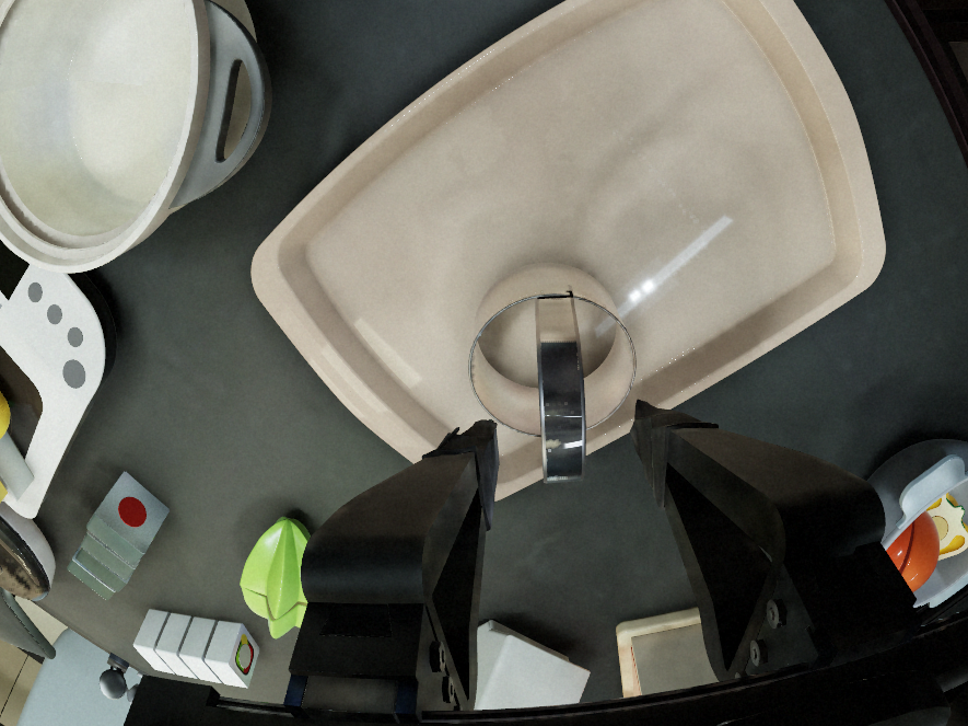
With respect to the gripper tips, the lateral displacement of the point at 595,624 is 34 millimeters to the right.
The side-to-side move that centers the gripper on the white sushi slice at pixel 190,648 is 249 millimeters to the left.
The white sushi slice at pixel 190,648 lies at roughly 288 millimeters from the camera.
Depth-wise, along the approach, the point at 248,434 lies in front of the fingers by 65 millimeters.
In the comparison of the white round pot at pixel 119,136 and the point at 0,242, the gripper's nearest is the white round pot at pixel 119,136.
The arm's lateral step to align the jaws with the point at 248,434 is 141 millimeters to the left.
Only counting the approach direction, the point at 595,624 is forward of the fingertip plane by 65 millimeters.
